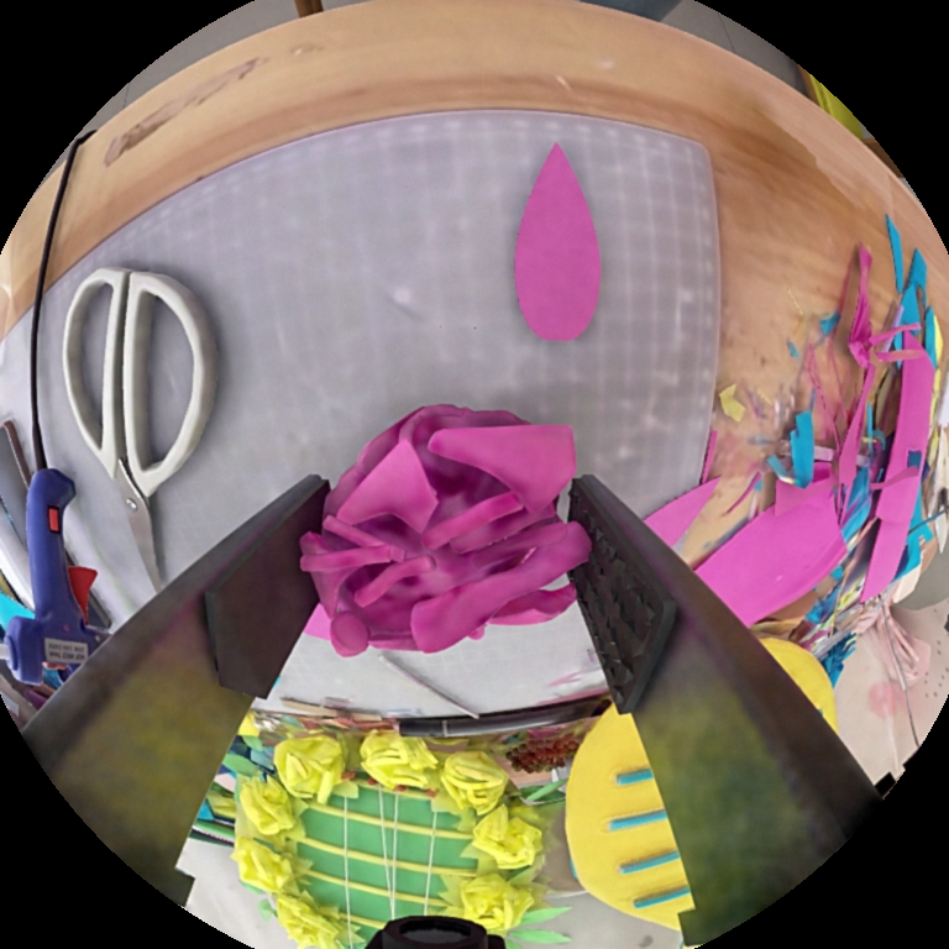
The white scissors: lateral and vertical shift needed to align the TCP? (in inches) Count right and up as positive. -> -4.3, 2.4
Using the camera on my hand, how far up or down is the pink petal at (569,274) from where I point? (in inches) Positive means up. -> 2.6
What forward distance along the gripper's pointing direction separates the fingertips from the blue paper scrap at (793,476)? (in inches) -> 1.4
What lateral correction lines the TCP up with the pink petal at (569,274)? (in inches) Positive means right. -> 1.3
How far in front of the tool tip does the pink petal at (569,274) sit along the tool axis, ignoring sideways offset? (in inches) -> 1.0
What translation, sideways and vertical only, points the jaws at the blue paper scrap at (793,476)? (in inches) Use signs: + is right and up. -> 6.2, 0.0
